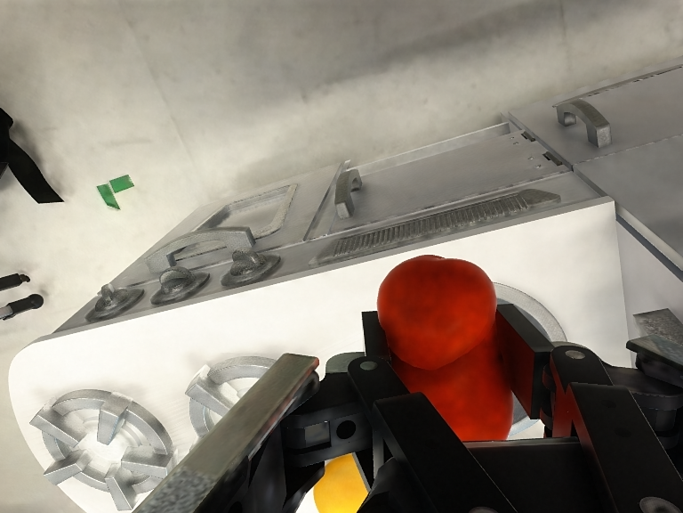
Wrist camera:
What is the depth value of the point at (x=226, y=116)? Measure in inches.
Approx. 30.4 inches.
Where along the depth axis is the cabinet door seen at (x=474, y=180), counting from the camera? Measure in inches.
Approx. 17.9 inches.
Depth to the toy oven knob seen at (x=116, y=298), please. Measure in inches.
Approx. 18.1 inches.
